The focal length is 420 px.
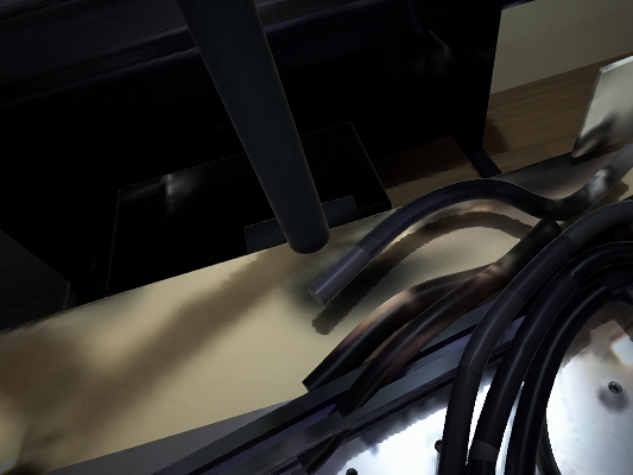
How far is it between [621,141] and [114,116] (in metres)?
0.912

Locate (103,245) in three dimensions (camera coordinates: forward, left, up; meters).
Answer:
(1.395, 0.690, -0.026)

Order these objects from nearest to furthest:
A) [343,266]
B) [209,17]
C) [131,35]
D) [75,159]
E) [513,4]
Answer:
[209,17] → [343,266] → [131,35] → [513,4] → [75,159]

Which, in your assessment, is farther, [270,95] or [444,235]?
[444,235]

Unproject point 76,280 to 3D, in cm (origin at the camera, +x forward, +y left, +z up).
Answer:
(134.6, 75.0, -13.7)

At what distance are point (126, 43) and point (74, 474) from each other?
827 millimetres

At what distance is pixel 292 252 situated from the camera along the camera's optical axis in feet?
0.881

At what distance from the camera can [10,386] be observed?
0.824 ft

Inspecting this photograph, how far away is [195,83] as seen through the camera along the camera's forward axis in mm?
891

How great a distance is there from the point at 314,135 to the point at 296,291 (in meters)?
0.756

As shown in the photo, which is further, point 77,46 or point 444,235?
point 77,46

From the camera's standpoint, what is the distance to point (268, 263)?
26.7cm

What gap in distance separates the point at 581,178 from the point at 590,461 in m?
0.165

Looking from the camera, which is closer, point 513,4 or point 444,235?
point 444,235

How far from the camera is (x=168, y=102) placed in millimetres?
908

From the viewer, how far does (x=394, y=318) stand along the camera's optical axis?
19.3 cm

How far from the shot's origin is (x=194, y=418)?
215 millimetres

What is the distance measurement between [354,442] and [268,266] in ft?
0.385

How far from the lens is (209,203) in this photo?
0.875 m

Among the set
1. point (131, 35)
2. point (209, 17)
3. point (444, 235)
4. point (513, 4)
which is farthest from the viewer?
point (513, 4)

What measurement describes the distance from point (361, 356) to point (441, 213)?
11.8 cm

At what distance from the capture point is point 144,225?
2.851 ft

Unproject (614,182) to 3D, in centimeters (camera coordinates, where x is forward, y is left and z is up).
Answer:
(22.1, -16.2, 3.0)
